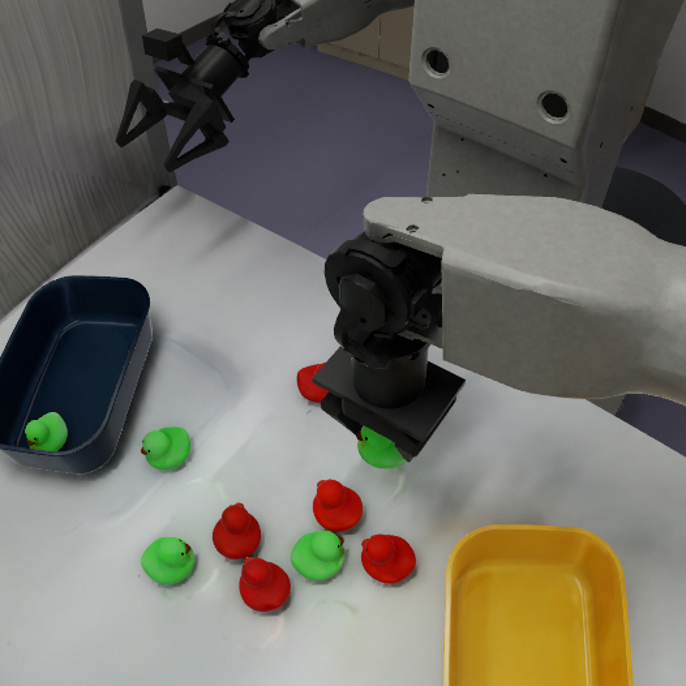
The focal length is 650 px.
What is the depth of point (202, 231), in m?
0.867
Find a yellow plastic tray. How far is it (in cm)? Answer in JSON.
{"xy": [564, 588], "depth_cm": 60.5}
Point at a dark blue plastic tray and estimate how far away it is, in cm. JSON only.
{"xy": [64, 363], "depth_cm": 72.4}
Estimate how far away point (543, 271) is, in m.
0.335
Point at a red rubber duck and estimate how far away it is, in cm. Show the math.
Position in the image: (381, 564)
Endpoints: (361, 558), (416, 558)
Size in pixels = 416 − 361 = 55 px
True size ≈ 5.1 cm
Depth = focal length × true size / size in pixels = 650 × 5.1 / 55 = 60.3 cm
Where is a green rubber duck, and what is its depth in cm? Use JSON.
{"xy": [180, 558], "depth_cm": 57.0}
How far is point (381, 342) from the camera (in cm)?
44.8
